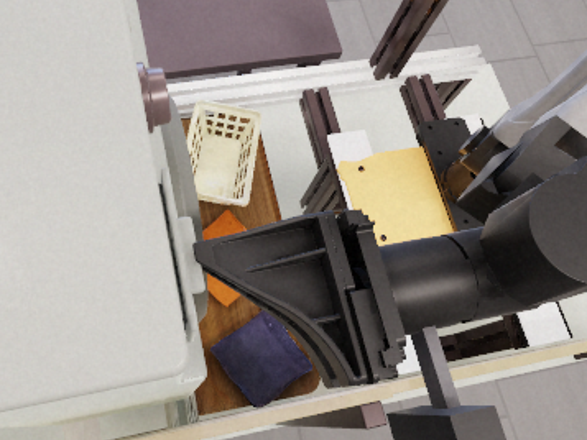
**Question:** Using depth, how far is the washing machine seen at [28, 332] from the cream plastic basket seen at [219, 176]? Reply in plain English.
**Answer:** The segment joining the washing machine seen at [28, 332] and the cream plastic basket seen at [219, 176] has a length of 58.2 cm.

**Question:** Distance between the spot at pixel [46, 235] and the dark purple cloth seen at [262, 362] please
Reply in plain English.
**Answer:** Taking depth into account, the spot at pixel [46, 235] and the dark purple cloth seen at [262, 362] are 50.4 cm apart.

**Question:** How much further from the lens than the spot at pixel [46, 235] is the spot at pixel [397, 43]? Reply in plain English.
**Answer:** Subtracting the depth of the spot at pixel [46, 235] from that of the spot at pixel [397, 43] gives 54.6 cm.

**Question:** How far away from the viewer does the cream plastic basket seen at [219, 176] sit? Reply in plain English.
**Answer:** The scene depth at the cream plastic basket seen at [219, 176] is 82.1 cm.

